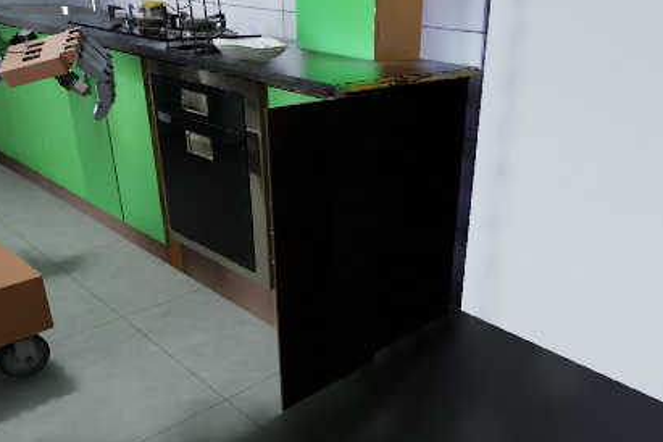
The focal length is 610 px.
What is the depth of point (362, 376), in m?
1.76
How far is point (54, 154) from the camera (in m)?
2.76
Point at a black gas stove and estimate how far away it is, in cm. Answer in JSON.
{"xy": [137, 33], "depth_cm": 209.6}
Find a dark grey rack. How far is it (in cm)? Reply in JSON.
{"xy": [195, 54], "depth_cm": 169.4}
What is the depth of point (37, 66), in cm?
121.6
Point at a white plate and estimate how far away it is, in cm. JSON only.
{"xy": [266, 42], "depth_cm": 175.1}
